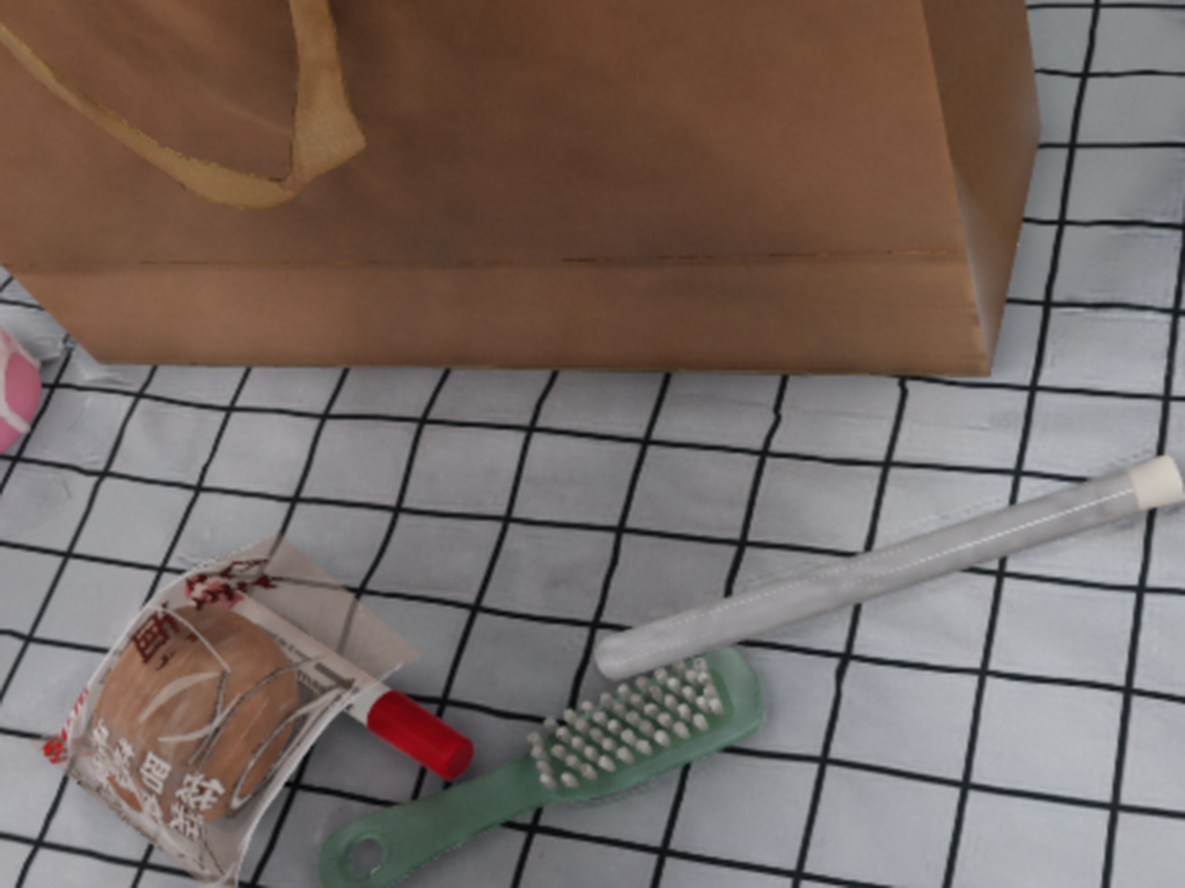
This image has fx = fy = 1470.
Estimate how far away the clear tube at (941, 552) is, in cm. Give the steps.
True size ≈ 19.2 cm
Edge pixels: (597, 663), (1132, 491)
Apparent size = √((1132 − 597)² + (663 − 491)²) = 562 px
Depth = focal length × true size / apparent size = 1470 × 19.2 / 562 = 50.2 cm
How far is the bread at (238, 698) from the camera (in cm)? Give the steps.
True size ≈ 10.9 cm
Edge pixels: (129, 827), (337, 582)
Apparent size = √((337 − 129)² + (827 − 582)²) = 321 px
Depth = focal length × true size / apparent size = 1470 × 10.9 / 321 = 49.9 cm
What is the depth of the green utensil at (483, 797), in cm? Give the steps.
True size ≈ 16.6 cm
Edge pixels: (318, 868), (760, 679)
Apparent size = √((760 − 318)² + (868 − 679)²) = 481 px
Depth = focal length × true size / apparent size = 1470 × 16.6 / 481 = 50.7 cm
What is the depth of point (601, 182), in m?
0.484
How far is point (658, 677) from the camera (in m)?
0.498
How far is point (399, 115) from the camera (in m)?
0.463
